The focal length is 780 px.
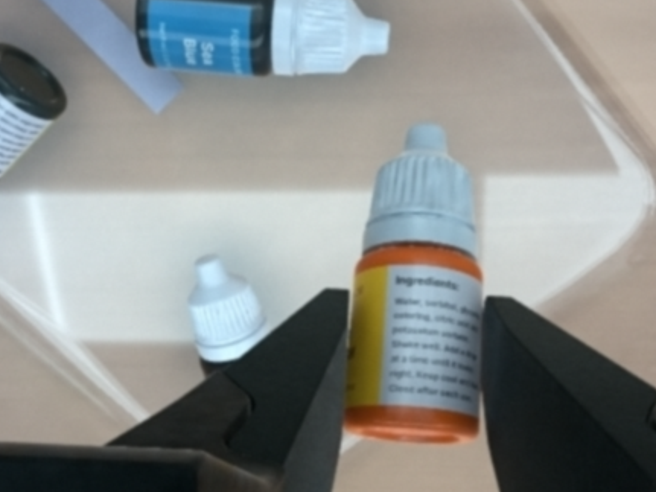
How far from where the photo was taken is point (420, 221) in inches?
4.23

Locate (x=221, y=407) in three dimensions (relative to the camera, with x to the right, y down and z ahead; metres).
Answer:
(-0.009, 0.014, 0.068)

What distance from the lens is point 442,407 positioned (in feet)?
0.32

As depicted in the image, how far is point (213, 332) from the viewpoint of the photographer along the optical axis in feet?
0.57

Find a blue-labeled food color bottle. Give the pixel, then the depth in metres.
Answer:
[257, 19], 0.143 metres

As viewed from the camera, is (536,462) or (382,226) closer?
(536,462)

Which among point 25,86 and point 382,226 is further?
point 25,86

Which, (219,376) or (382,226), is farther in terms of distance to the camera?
(382,226)

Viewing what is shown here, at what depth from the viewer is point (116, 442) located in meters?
0.06

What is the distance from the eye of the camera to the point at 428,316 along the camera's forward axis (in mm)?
102

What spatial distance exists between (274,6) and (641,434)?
0.344ft

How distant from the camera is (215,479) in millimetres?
39

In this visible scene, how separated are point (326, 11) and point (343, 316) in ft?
0.24

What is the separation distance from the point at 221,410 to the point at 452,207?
0.05 m

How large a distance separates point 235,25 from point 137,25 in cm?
1.8

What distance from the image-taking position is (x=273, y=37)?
0.14m

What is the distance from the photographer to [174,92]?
0.555 ft

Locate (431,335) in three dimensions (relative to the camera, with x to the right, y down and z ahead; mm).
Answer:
(13, 12, 101)
